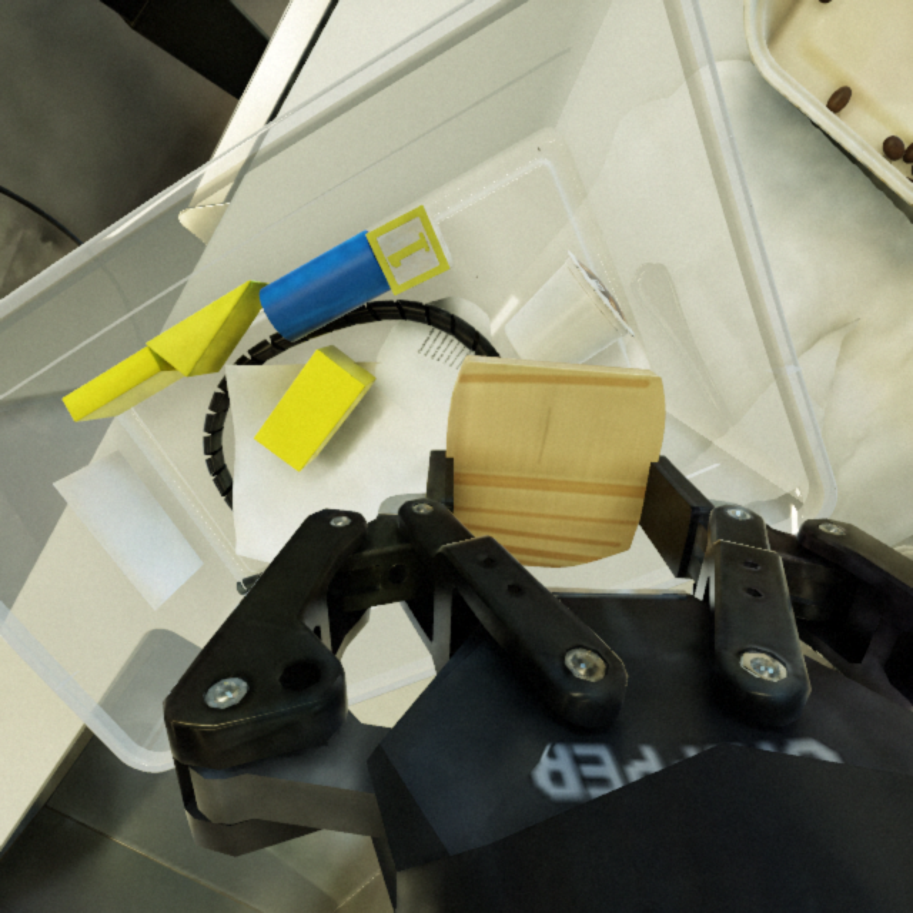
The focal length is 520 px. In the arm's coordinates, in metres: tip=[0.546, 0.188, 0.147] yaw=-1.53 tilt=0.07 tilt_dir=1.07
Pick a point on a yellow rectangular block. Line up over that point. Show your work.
Yellow rectangular block: at (321, 384)
Going straight down, the gripper lands at: (517, 390)
Offset right in the picture ~ -0.101 m
Offset up in the picture ~ 0.005 m
Picture right, in the arm's axes = (cos(yaw), sin(yaw)) = (cos(-1.53), sin(-1.53)) = (0.041, -0.999)
Picture up, in the arm's axes = (-sin(yaw), cos(yaw)) = (0.999, 0.041)
Move = offset right * picture right + offset up * picture up = -0.101 * (0.041, -0.999) + 0.005 * (0.999, 0.041) = (0.001, 0.101) m
New position = tip + move = (0.546, 0.188) + (0.001, 0.101) = (0.547, 0.289) m
Length of the move = sqrt(0.001**2 + 0.101**2) = 0.101 m
Lined up already (within 0.02 m)? 0.101 >= 0.02, so no
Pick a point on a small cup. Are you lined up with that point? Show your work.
Small cup: at (571, 310)
Going straight down, the gripper lands at: (517, 390)
Offset right in the picture ~ 0.017 m
Offset up in the picture ~ 0.047 m
Picture right, in the arm's axes = (cos(yaw), sin(yaw)) = (cos(-1.53), sin(-1.53)) = (0.041, -0.999)
Picture up, in the arm's axes = (-sin(yaw), cos(yaw)) = (0.999, 0.041)
Move = offset right * picture right + offset up * picture up = 0.017 * (0.041, -0.999) + 0.047 * (0.999, 0.041) = (0.048, -0.015) m
New position = tip + move = (0.546, 0.188) + (0.048, -0.015) = (0.594, 0.173) m
Length of the move = sqrt(0.048**2 + (-0.015)**2) = 0.050 m
Lined up (within 0.02 m)? 0.050 >= 0.02, so no
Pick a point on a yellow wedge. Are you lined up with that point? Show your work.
Yellow wedge: at (199, 343)
Going straight down, the gripper lands at: (517, 390)
Offset right in the picture ~ -0.160 m
Offset up in the picture ~ 0.024 m
Picture right, in the arm's axes = (cos(yaw), sin(yaw)) = (cos(-1.53), sin(-1.53)) = (0.041, -0.999)
Picture up, in the arm's axes = (-sin(yaw), cos(yaw)) = (0.999, 0.041)
Move = offset right * picture right + offset up * picture up = -0.160 * (0.041, -0.999) + 0.024 * (0.999, 0.041) = (0.017, 0.161) m
New position = tip + move = (0.546, 0.188) + (0.017, 0.161) = (0.563, 0.349) m
Length of the move = sqrt(0.017**2 + 0.161**2) = 0.162 m
Lined up (within 0.02 m)? 0.162 >= 0.02, so no
